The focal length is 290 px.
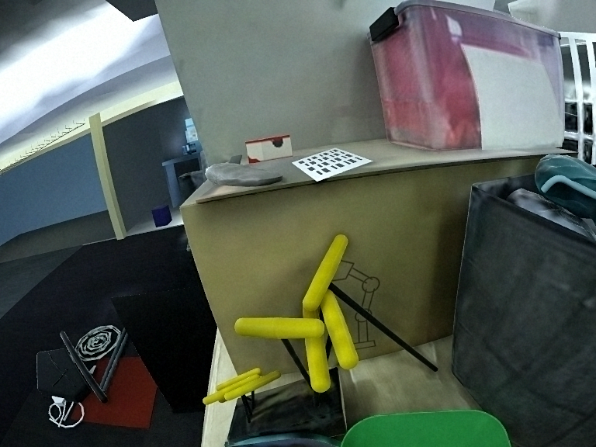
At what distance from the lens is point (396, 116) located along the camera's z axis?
0.54 meters

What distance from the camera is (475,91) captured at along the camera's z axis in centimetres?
39.9

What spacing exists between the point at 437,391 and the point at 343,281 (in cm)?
24.3

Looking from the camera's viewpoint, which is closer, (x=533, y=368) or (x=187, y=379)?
(x=533, y=368)

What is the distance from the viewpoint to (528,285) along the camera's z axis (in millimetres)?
213

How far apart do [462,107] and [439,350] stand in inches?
17.00

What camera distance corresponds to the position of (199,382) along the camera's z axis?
1.37 m

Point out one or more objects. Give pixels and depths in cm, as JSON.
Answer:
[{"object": "teal cloth", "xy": [554, 179], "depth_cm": 20.0}, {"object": "translucent container", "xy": [442, 77], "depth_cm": 38.9}]

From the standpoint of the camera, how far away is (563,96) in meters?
0.40

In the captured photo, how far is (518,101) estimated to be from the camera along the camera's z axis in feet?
1.33

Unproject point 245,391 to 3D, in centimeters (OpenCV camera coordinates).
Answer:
(-6.3, 20.1, 29.9)

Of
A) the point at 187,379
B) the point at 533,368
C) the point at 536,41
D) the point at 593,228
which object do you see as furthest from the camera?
the point at 187,379

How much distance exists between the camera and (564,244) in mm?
167

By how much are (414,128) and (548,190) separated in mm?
298

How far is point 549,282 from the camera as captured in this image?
0.611ft

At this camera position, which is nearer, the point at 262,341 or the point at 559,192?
the point at 559,192

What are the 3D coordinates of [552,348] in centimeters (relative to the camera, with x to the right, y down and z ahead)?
(24.2, 11.8, 17.7)

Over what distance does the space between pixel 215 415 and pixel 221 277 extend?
24.0cm
